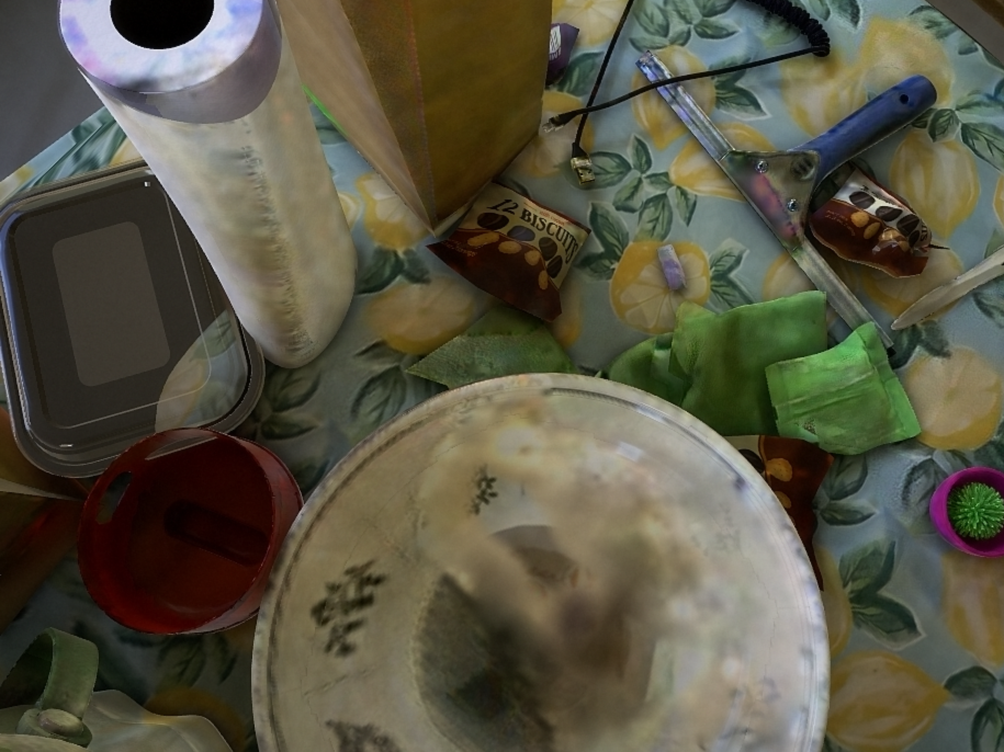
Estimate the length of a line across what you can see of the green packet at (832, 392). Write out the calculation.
Actual span ≈ 7.6 cm
Edge pixels: (816, 354), (859, 453)
Apparent span = √((859 - 816)² + (453 - 354)²) = 108 px
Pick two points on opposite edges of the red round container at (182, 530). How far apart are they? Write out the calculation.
Actual span ≈ 12.6 cm
Edge pixels: (140, 632), (224, 434)
Apparent span = √((224 - 140)² + (632 - 434)²) = 215 px
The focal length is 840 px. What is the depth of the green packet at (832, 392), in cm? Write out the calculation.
Depth = focal length · actual span / apparent span = 840 · 7.6 / 108 = 59.1 cm
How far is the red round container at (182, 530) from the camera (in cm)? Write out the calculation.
Depth = focal length · actual span / apparent span = 840 · 12.6 / 215 = 49.2 cm
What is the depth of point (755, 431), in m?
0.587
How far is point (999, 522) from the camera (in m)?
0.577
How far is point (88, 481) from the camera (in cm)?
56.9
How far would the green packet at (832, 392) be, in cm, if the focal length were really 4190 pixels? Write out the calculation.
Depth = focal length · actual span / apparent span = 4190 · 7.6 / 108 = 294.9 cm
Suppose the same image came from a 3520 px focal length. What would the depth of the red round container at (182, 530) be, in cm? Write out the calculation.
Depth = focal length · actual span / apparent span = 3520 · 12.6 / 215 = 206.3 cm
